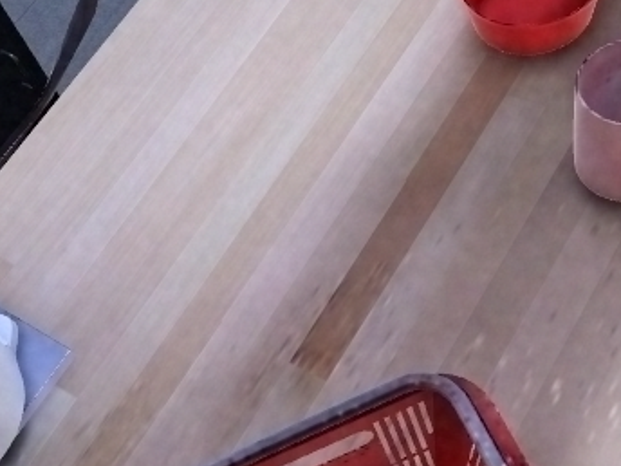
Query: Checking: how far is the pink cup @ (616,93) from the spot at (42,8) in centimetres? No need to be exact.
Result: 176 centimeters.
Query: Identify whichever of the spot at (345,434) and the pink cup @ (616,93) lies farther from the camera.
Result: The pink cup @ (616,93).
Query: Which lies at a shorter distance from the camera: the spot at (13,410) or the spot at (396,409)?
Result: The spot at (396,409).
Query: whether the spot at (551,29) is farther from the viewer than the spot at (345,432)
True or false?
Result: True.
